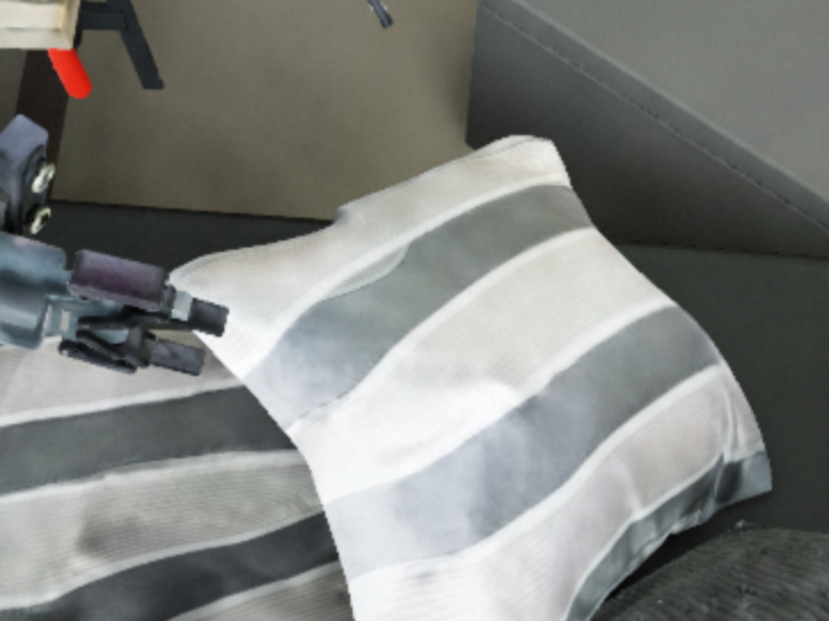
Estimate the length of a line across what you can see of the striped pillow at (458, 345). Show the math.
Real size ≈ 38.8 cm
Edges: (376, 192), (599, 605)
Size in the image = √((599 - 376)² + (605 - 192)²) = 469 px
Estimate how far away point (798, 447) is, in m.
0.981
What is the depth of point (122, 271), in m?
0.616
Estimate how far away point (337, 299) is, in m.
0.714
